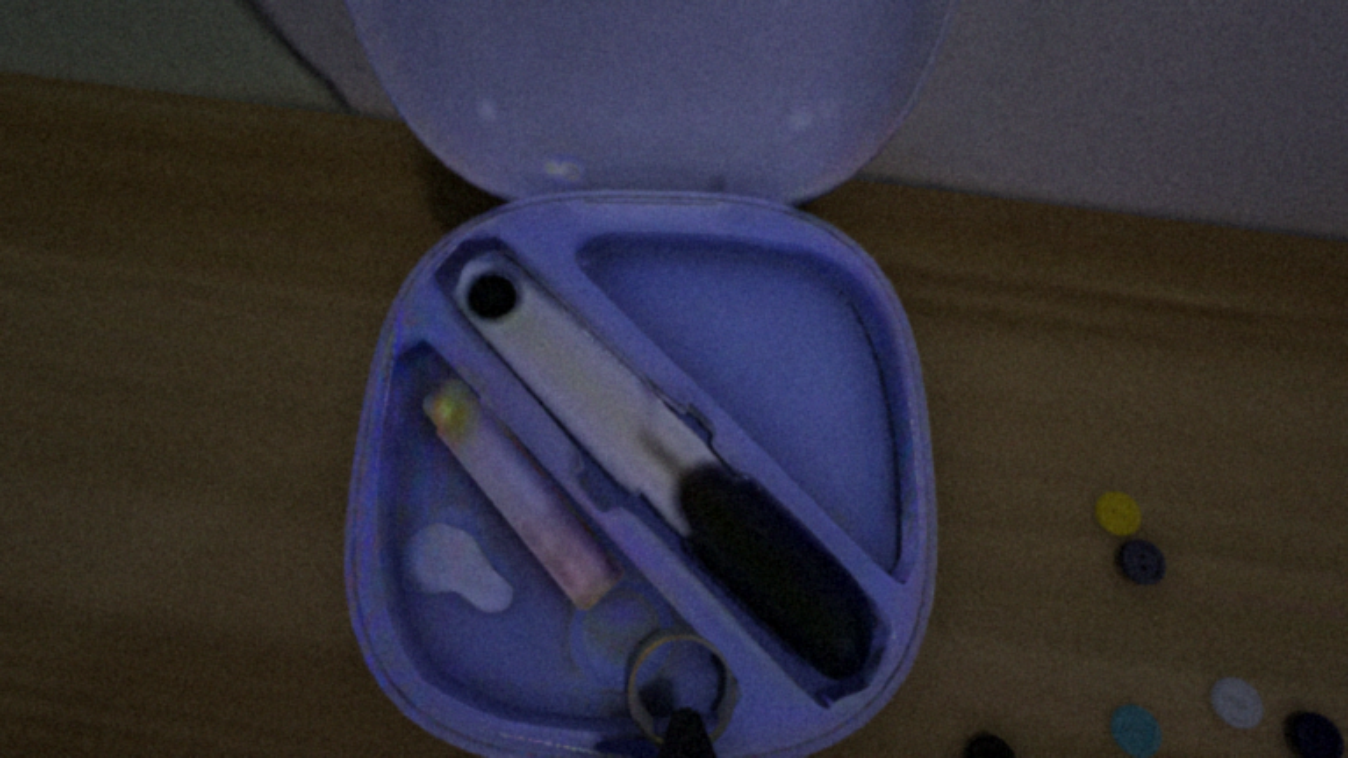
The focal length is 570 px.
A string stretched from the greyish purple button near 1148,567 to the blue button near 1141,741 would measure 4.1 centimetres.
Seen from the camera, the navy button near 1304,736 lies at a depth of 13.9 centimetres.
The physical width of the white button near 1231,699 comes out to 1.2 centimetres.
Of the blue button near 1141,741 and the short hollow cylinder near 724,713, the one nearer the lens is the short hollow cylinder.
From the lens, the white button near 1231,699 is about 14.2 centimetres away.
